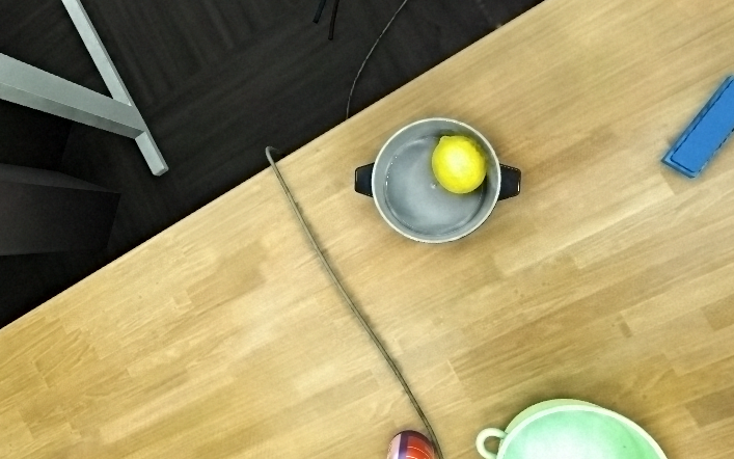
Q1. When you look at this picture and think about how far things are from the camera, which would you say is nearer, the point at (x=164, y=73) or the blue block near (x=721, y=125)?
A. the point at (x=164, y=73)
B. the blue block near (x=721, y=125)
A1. B

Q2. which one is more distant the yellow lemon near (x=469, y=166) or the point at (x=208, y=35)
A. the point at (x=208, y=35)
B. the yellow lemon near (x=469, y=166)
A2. A

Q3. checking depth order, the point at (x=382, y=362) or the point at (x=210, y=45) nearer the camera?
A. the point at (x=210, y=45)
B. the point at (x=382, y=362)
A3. B

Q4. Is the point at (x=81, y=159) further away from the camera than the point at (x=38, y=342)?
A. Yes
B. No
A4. A

